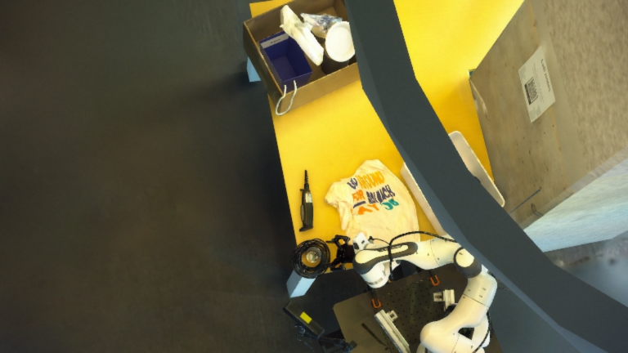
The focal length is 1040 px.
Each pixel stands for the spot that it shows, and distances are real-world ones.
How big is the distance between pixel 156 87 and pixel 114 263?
36.86 inches

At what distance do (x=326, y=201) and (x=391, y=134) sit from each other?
1975 mm

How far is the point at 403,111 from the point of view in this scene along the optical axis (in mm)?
2478

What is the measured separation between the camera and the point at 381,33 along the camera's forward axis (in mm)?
2522

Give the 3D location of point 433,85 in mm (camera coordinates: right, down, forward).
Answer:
(535, -407, 4659)

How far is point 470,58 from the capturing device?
15.446 ft

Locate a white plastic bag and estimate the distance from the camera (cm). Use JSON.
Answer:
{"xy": [310, 43], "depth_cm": 431.4}

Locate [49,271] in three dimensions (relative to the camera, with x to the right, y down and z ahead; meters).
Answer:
(-1.289, 0.464, 5.081)

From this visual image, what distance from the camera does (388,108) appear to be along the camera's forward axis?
2477 mm

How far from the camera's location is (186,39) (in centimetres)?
544.4

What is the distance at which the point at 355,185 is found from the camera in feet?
14.698

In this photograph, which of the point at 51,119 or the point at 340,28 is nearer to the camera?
the point at 340,28

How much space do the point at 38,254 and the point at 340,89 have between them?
1723 millimetres

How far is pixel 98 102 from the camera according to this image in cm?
531.5

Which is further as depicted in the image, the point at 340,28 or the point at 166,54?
the point at 166,54

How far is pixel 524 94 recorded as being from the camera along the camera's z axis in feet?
13.144

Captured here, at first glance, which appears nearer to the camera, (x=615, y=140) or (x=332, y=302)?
(x=615, y=140)

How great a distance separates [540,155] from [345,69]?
910 mm
